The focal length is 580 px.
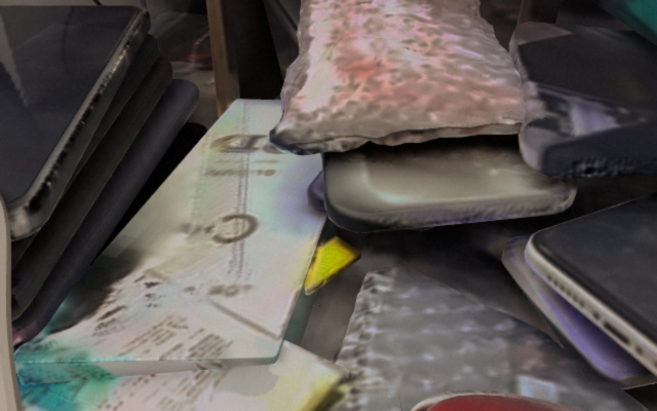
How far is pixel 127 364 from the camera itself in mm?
152

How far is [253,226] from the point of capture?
0.647ft

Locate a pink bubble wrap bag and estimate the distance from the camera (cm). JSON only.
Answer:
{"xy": [366, 50], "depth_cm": 19.2}

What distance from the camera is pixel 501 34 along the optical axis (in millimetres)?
379

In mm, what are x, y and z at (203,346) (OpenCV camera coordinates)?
(-33, 37, 155)

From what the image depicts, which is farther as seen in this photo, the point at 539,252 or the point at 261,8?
the point at 261,8

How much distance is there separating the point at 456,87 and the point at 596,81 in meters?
0.050

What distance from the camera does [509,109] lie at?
0.172 meters

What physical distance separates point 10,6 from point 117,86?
0.093 metres

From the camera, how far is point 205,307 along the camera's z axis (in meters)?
0.166

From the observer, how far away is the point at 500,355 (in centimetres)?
15.9

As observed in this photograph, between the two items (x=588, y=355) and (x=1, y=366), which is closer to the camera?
(x=1, y=366)

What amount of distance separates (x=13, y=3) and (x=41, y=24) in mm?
100

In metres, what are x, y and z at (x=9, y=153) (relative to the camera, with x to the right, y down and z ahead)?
(-0.084, -0.014, 0.155)

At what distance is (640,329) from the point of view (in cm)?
14.3

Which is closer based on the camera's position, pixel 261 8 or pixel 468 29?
pixel 468 29

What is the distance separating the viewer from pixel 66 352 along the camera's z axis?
0.152 metres

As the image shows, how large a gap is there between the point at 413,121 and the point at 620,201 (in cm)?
13.9
